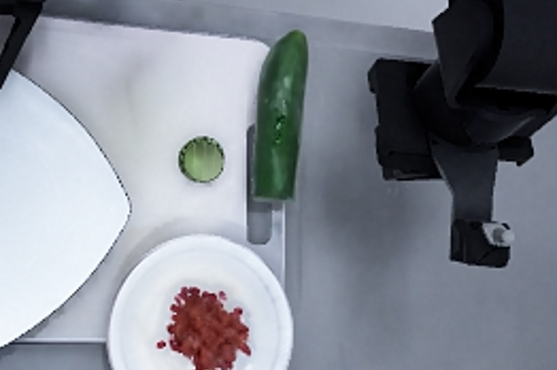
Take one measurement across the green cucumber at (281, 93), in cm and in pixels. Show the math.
Physical size ≈ 15.0 cm
Edges: (272, 201), (286, 34)
Size in the image = √((286 - 272)² + (201 - 34)²) = 168 px
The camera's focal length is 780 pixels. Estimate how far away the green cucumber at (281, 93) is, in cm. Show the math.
Depth = focal length · physical size / size in the image = 780 · 15.0 / 168 = 69.6 cm
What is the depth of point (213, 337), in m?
0.612
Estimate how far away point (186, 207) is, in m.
0.660
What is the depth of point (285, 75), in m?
0.670
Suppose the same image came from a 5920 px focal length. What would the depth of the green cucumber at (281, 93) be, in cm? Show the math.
Depth = focal length · physical size / size in the image = 5920 · 15.0 / 168 = 528.6 cm
